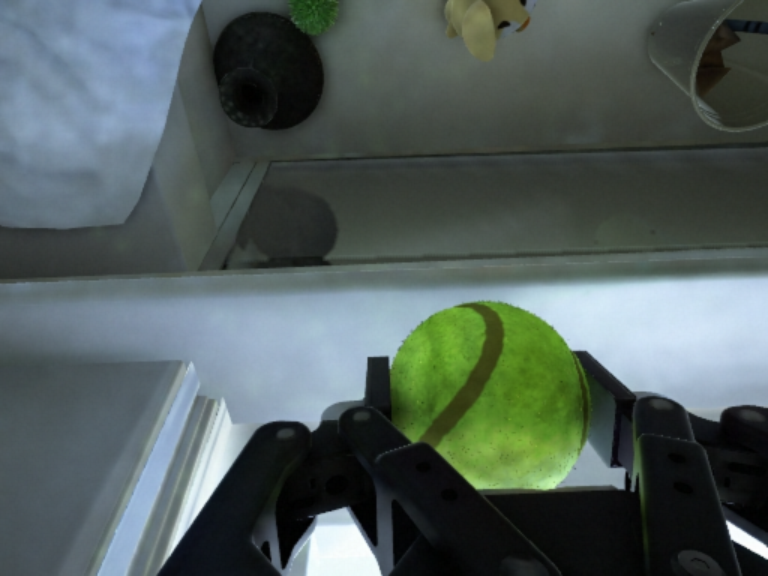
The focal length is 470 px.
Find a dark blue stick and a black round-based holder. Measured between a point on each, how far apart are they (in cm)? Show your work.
Dark blue stick: pixel (738, 26), depth ≈ 35.0 cm
Black round-based holder: pixel (254, 50), depth ≈ 38.4 cm
Gap in the image plane ≈ 37.2 cm
Depth gap = 38.4 − 35.0 = 3.4 cm
Total distance = √(gap in the image plane² + depth gap²) = √(37.2² + 3.4²) = 37.4 cm
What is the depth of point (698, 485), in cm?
8.4
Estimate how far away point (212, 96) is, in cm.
39.6
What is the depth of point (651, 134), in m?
0.449
